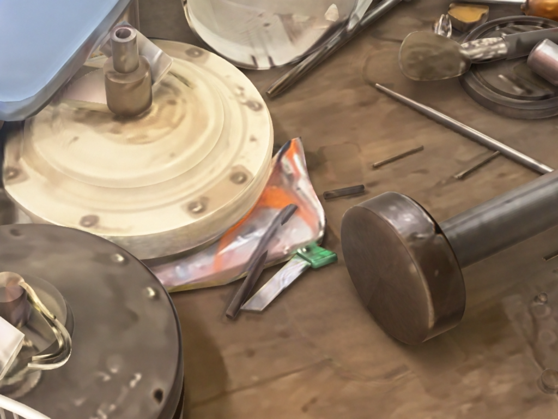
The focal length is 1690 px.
* **measured depth of point (276, 19):** 115 cm
* **viewer distance to the green handled knife located at (284, 279):** 100 cm
* **point (227, 115) depth (from camera):** 102 cm
* **range to point (437, 113):** 109 cm
* **depth at the utensil located at (416, 49):** 109 cm
* **distance camera to the small orange-tan block located at (478, 15):** 114 cm
